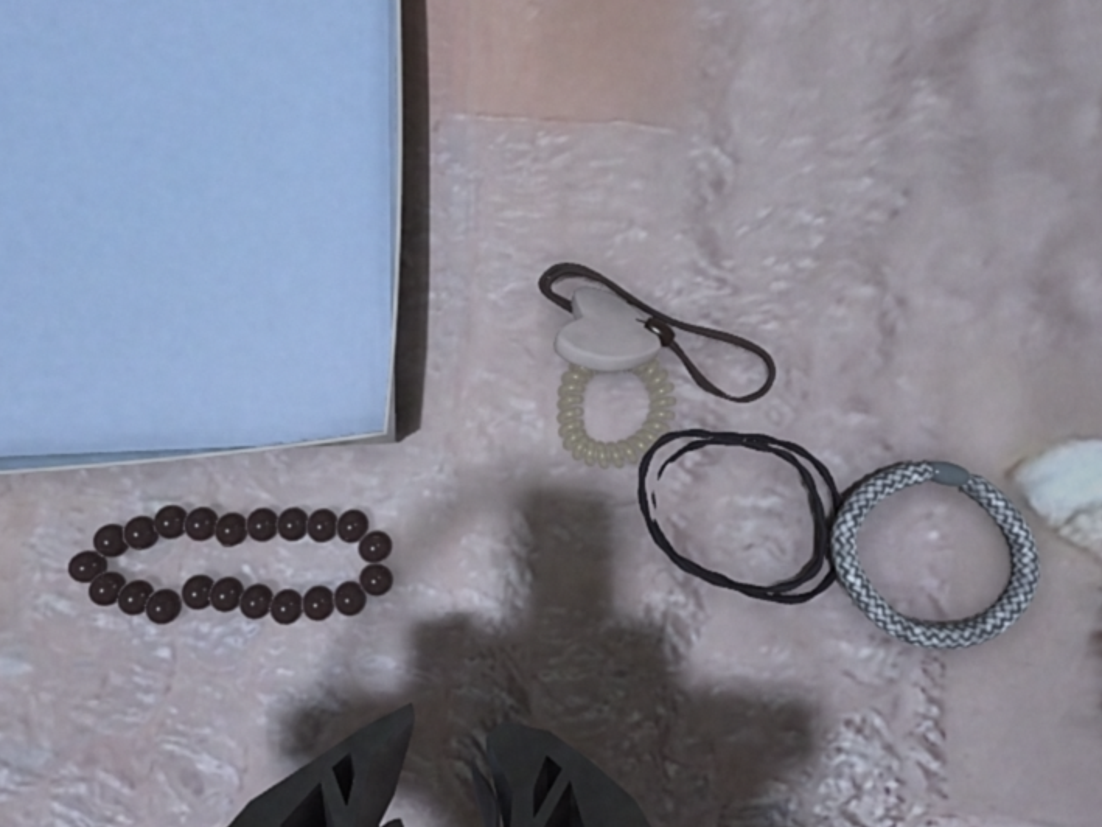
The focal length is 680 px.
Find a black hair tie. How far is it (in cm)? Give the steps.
Location: (760, 443)
Opposite edges: (640, 508), (824, 523)
Size in pixels = sqrt((824 - 640)^2 + (523 - 508)^2) = 185 px
Physical size: about 5.6 cm
Distance from the camera = focal length * physical size / size in pixels = 680 * 5.6 / 185 = 20.6 cm
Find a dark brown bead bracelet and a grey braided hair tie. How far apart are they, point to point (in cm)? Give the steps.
Dark brown bead bracelet: pixel (199, 594), depth: about 20.0 cm
Grey braided hair tie: pixel (1011, 521), depth: about 20.8 cm
Offset in the image plane: about 24.6 cm
Depth offset = 20.8 - 20.0 = 0.8 cm
Total distance = sqrt(offset in the image plane^2 + depth offset^2) = sqrt(24.6^2 + 0.8^2) = 24.6 cm
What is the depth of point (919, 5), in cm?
24.8
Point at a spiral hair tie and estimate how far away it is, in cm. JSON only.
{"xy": [578, 381], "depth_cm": 21.4}
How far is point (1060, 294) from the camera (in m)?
0.228
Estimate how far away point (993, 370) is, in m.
0.223
